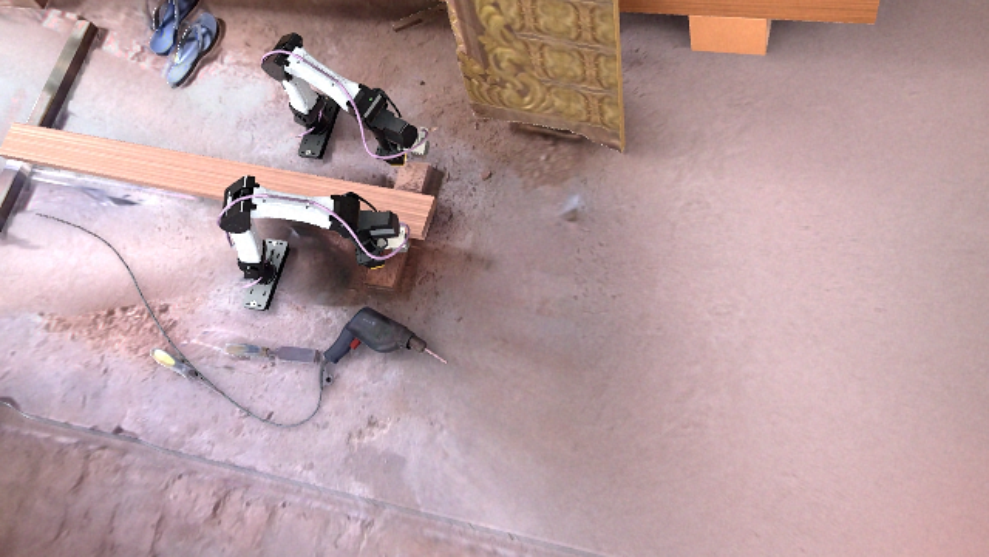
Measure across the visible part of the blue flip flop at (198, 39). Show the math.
Physical span ≈ 24.1 cm
Endpoints: (166, 77), (216, 19)
Span in the image = √((216 − 166)² + (77 − 19)²) = 77 px
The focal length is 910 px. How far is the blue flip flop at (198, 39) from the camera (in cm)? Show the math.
Distance from the camera = focal length × physical span ÷ span in the image = 910 × 24.1 ÷ 77 = 284.8 cm
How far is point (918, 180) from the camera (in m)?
2.126
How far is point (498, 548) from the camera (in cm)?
208.2
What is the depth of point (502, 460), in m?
2.112
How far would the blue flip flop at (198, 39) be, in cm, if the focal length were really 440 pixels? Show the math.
Distance from the camera = focal length × physical span ÷ span in the image = 440 × 24.1 ÷ 77 = 137.7 cm
